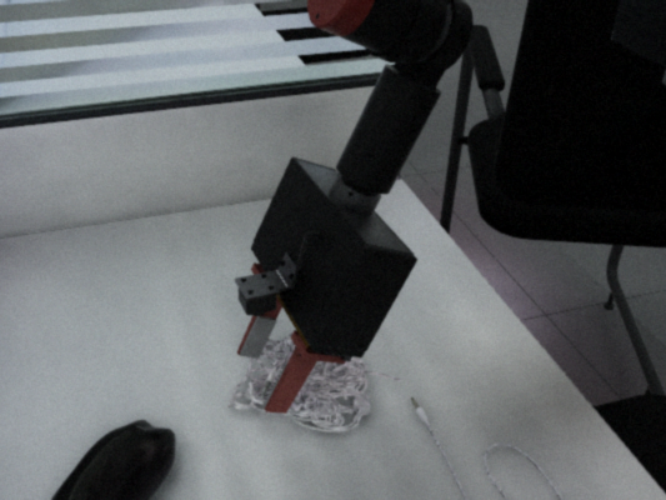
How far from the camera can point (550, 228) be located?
1.345m

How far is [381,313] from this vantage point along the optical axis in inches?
20.31

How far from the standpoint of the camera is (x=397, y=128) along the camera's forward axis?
19.64 inches

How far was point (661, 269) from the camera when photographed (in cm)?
210.8

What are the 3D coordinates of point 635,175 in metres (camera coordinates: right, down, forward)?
(0.498, -0.122, 1.214)

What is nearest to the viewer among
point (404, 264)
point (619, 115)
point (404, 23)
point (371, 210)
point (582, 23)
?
point (404, 23)

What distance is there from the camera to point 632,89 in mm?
1106

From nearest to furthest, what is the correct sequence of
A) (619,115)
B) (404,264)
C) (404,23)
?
(404,23) < (404,264) < (619,115)

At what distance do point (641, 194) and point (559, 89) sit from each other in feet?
0.862

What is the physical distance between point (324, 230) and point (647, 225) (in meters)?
0.994

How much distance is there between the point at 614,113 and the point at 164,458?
2.923 ft

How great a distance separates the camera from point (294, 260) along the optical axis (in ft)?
1.809

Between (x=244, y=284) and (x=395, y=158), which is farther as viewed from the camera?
(x=244, y=284)

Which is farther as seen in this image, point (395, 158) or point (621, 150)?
point (621, 150)

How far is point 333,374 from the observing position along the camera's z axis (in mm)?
649

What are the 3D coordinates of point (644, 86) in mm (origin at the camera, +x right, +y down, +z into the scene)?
(465, -244, 1101)

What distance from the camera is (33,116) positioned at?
29.90 inches

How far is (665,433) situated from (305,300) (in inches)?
35.60

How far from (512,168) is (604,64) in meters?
0.220

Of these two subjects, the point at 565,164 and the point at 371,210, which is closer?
the point at 371,210

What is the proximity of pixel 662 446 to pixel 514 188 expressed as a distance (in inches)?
18.75

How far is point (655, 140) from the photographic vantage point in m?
1.165

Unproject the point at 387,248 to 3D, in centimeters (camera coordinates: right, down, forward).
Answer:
(3.7, -0.1, 49.4)
